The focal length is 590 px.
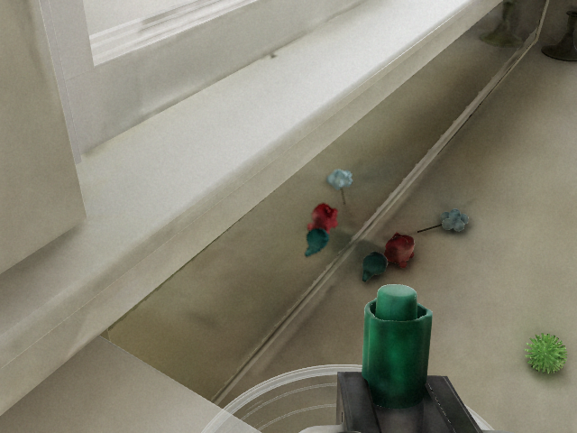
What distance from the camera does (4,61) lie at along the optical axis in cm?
23.1

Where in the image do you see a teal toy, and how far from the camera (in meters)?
[379, 264], 0.684 meters

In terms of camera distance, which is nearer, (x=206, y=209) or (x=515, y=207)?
(x=206, y=209)

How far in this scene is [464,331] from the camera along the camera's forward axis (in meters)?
0.63

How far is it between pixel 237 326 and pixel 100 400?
23.1cm

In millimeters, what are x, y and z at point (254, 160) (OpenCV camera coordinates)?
(-21, -34, 356)

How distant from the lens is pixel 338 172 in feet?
1.99

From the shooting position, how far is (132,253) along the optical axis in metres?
0.28

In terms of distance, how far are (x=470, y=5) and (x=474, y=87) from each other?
1.286ft

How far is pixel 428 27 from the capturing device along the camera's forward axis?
552 millimetres

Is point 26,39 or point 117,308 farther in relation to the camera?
point 117,308

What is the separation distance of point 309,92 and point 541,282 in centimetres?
42.9

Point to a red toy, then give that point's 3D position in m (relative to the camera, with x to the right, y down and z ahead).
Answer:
(398, 254), at (0.132, 0.046, 0.703)

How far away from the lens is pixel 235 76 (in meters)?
0.45

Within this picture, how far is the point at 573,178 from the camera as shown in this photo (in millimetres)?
891

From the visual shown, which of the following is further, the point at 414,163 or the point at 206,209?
the point at 414,163

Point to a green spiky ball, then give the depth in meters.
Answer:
(544, 349), 0.575 meters

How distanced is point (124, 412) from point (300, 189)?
29.0 cm

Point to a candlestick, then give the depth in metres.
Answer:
(562,50), 1.284 metres

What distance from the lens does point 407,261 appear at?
2.377 feet

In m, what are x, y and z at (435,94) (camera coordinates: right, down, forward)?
(0.204, -0.169, 0.813)
